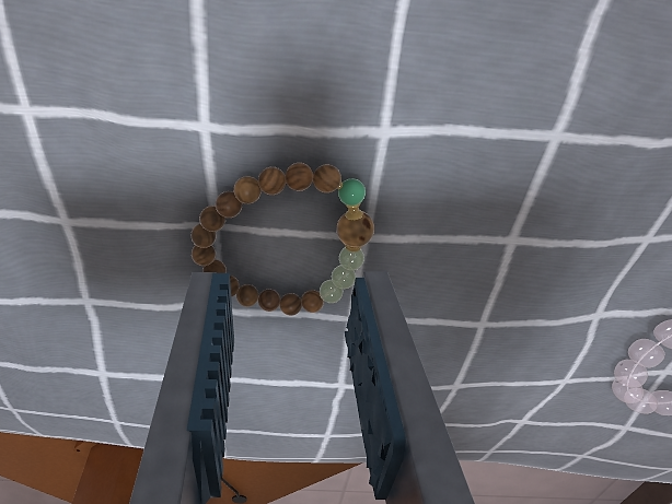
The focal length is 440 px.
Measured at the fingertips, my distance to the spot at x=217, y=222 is 3.9 cm.
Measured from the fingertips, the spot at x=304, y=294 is 4.6 cm away.
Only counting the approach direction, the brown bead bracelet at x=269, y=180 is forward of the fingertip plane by 3.1 cm.
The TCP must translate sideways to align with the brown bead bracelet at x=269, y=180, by 0.5 cm to the left.
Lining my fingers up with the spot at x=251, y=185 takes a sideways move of 1.0 cm to the left.
